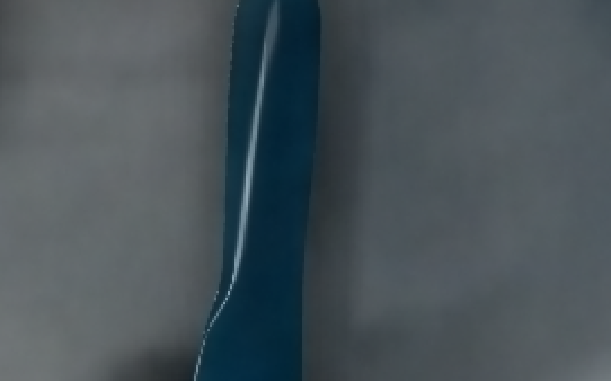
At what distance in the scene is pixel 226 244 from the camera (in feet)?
0.483

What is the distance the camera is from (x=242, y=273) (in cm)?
14.7

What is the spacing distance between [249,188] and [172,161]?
1.05 inches

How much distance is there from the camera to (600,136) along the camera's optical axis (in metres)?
0.169

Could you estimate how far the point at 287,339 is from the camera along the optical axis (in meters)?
0.149

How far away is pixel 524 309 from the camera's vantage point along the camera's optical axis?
173mm

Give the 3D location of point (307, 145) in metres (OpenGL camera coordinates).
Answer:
(0.000, 0.007, -0.147)

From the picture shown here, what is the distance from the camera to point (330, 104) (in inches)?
6.58

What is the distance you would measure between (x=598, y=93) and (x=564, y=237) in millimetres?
25

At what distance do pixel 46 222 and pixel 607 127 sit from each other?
96 millimetres

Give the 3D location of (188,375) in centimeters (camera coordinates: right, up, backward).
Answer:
(-2.1, -3.3, -17.3)

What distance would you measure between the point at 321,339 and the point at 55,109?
0.060m

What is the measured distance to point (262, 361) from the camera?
0.491 feet

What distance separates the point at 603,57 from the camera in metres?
0.167
